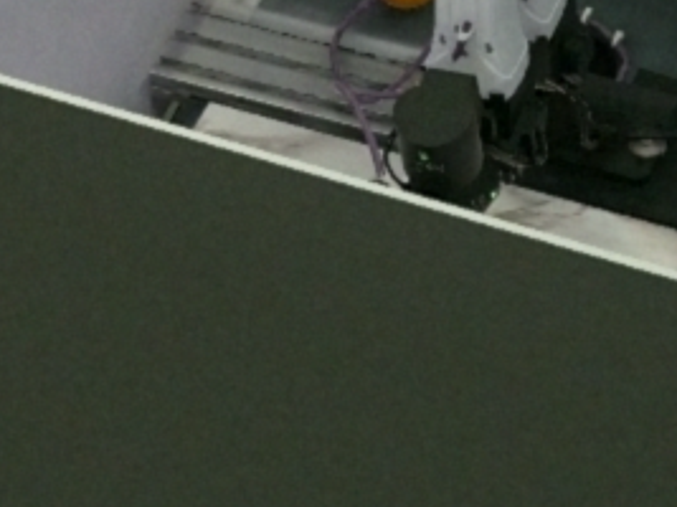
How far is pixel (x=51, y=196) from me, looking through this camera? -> approx. 2.17 m
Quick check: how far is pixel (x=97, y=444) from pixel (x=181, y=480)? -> approx. 0.05 m
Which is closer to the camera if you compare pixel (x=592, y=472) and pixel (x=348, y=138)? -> pixel (x=592, y=472)
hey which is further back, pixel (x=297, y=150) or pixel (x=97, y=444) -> pixel (x=297, y=150)
